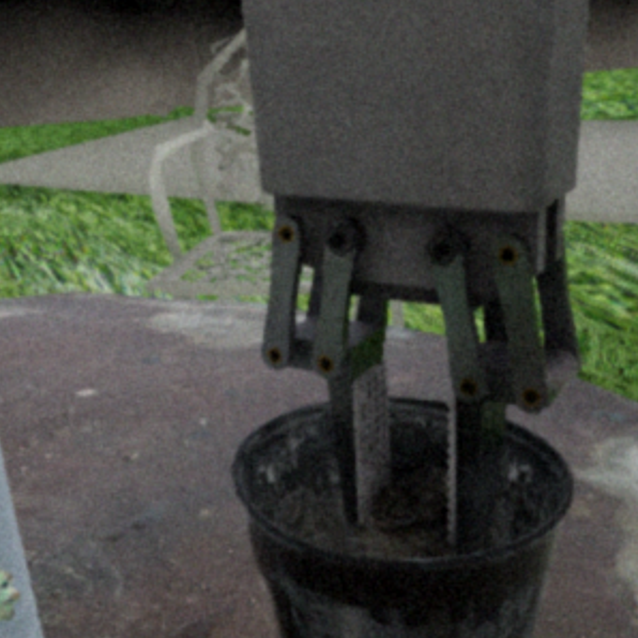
As seen in the photo, which lies farther from the camera: pixel (352, 35) or pixel (78, 324)?
Answer:
I think pixel (78, 324).
the camera and pixel (527, 377) more than 9 in apart?
Answer:
yes
How far back from the lens is pixel (200, 517)?
Answer:
About 19.9 in from the camera.
